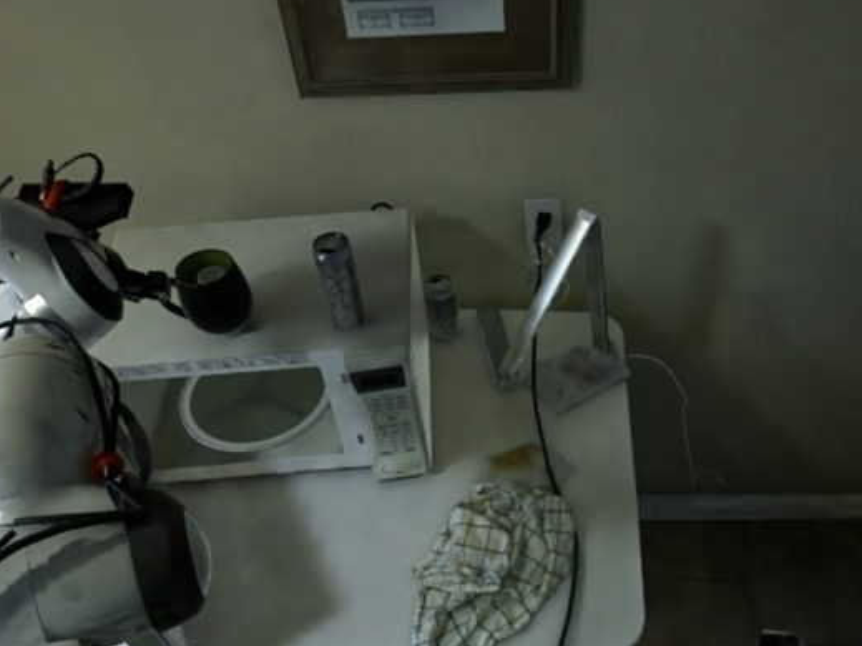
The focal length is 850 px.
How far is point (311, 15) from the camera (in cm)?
136.0
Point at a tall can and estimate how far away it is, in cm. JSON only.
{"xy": [346, 316], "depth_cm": 130.6}
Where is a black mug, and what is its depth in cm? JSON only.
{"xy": [228, 314], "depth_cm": 128.3}
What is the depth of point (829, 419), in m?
2.128
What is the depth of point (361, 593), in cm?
138.1
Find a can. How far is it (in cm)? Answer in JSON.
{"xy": [440, 288], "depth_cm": 168.7}
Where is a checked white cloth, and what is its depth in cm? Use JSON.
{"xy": [490, 537], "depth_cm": 138.5}
